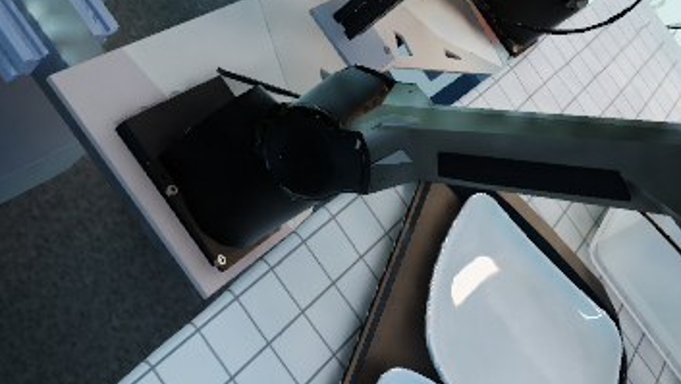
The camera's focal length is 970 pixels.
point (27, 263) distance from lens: 1468 mm.
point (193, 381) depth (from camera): 638 mm.
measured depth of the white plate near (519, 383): 858 mm.
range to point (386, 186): 601 mm.
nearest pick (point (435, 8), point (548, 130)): Point (548, 130).
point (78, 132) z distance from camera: 721 mm.
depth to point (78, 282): 1513 mm.
